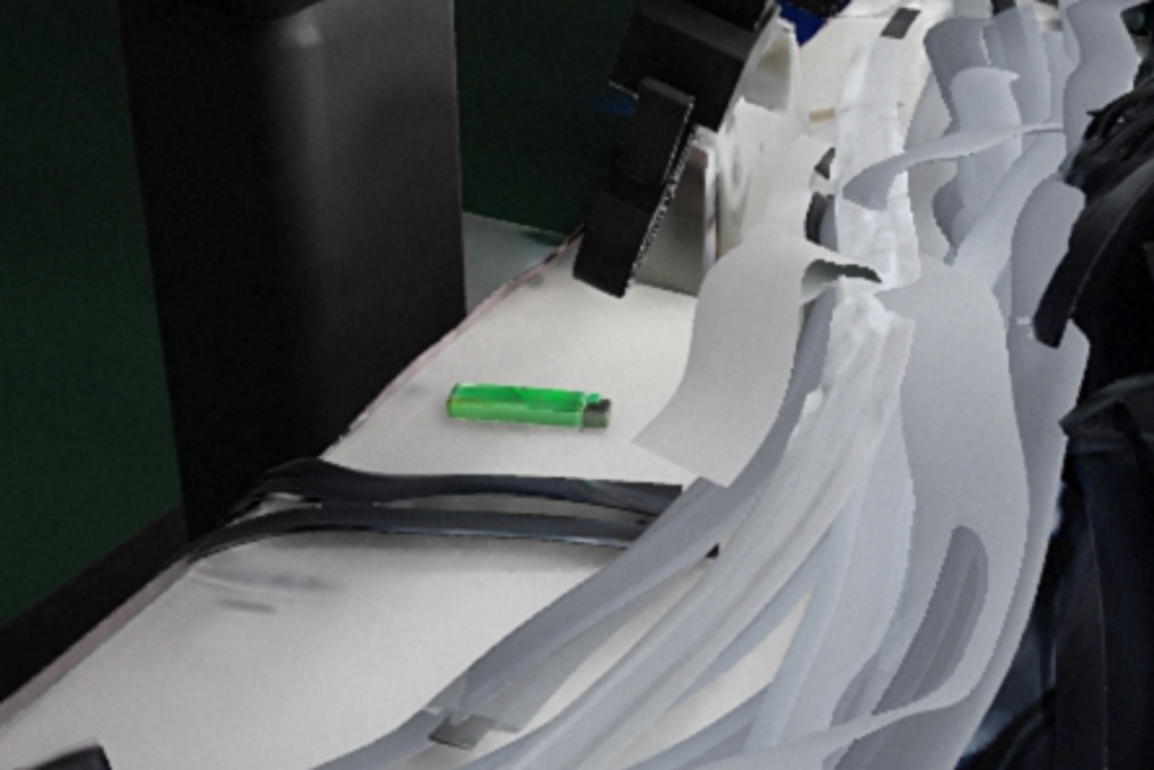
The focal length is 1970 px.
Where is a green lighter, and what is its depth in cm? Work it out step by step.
Location: (527, 410)
Endpoints: (446, 399), (611, 411)
Span in the image = sqrt((611 - 446)^2 + (411 - 399)^2) = 165 px
Physical span ≈ 8.2 cm
Distance from the camera = focal length * physical span / span in the image = 1970 * 8.2 / 165 = 97.9 cm
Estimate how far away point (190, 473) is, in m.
1.290
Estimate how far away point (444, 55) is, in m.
1.235
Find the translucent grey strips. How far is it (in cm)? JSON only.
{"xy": [781, 530], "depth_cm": 78.5}
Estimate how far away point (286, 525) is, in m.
0.866
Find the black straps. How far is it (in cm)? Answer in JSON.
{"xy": [343, 496], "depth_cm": 89.1}
